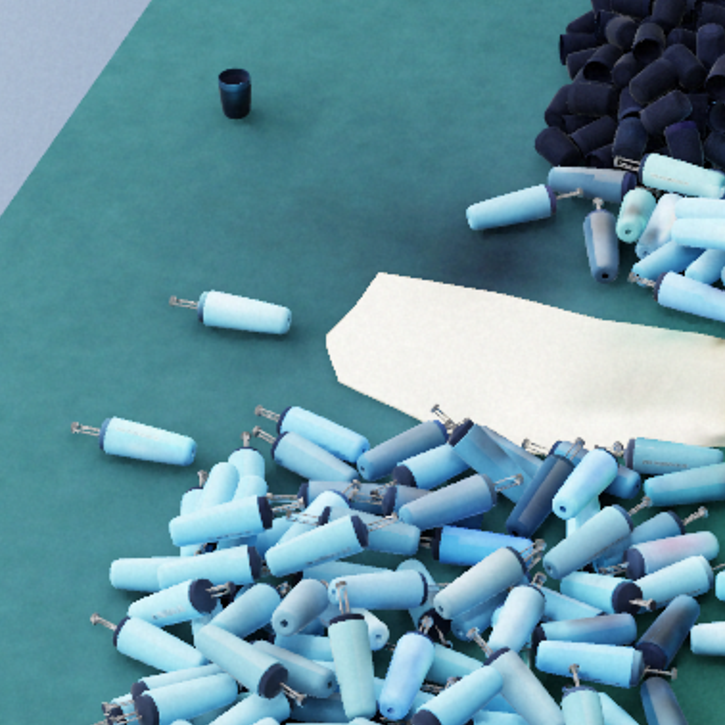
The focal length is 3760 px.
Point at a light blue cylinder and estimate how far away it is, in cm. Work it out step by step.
Position in the image: (150, 438)
Opposite edges: (71, 427), (195, 452)
Span in the image = √((195 - 71)² + (452 - 427)²) = 126 px
Real span ≈ 13.2 cm
Distance = focal length × real span / span in the image = 3760 × 13.2 / 126 = 393.9 cm
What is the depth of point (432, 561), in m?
3.594
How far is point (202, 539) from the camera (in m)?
3.514
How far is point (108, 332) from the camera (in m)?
3.890
